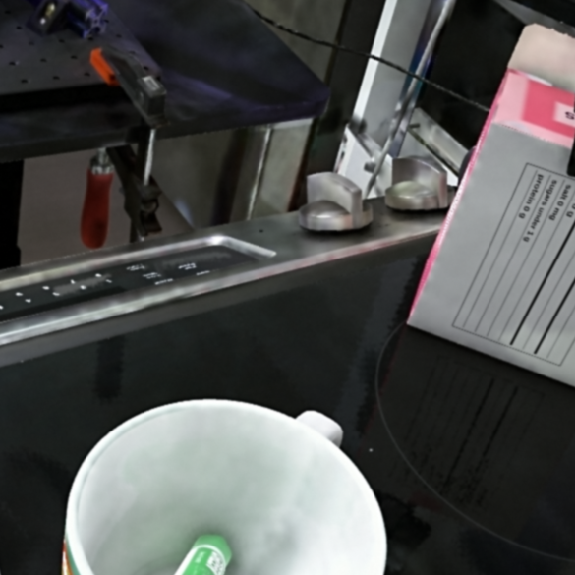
range offset the surface at 178,231 behind the stove knob located at 343,195: 57.7 in
depth order the surface at 483,301 vs the surface at 17,248 - farther: The surface at 17,248
the surface at 241,178 farther than the surface at 293,441 by: 57.2 in
farthest of the surface at 12,533 and the surface at 291,157: The surface at 291,157
